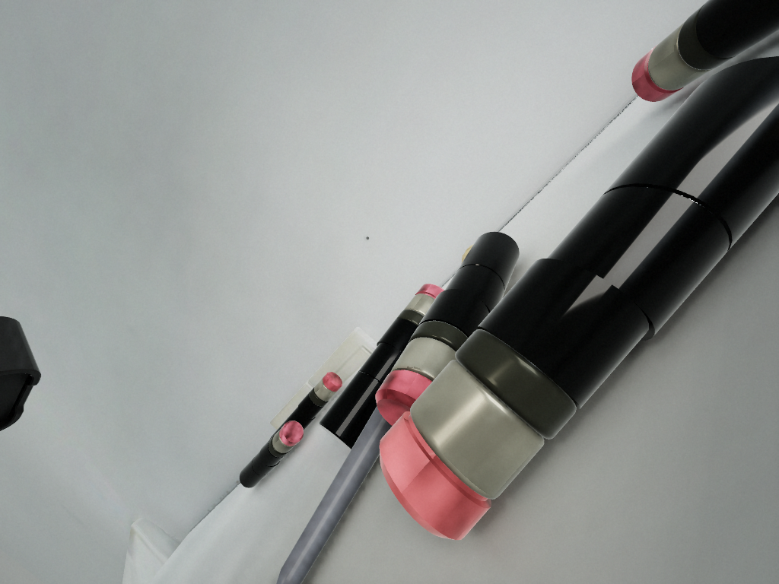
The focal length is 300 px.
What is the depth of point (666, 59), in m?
0.10
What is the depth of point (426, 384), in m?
0.07
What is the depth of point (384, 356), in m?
0.13
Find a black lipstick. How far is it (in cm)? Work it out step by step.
Position in the image: (682, 191)
Endpoints: (647, 144), (745, 230)
Apparent size = √((745 - 647)² + (230 - 144)²) = 130 px
Real size ≈ 1.8 cm
Depth = focal length · real size / apparent size = 300 · 1.8 / 130 = 4.2 cm
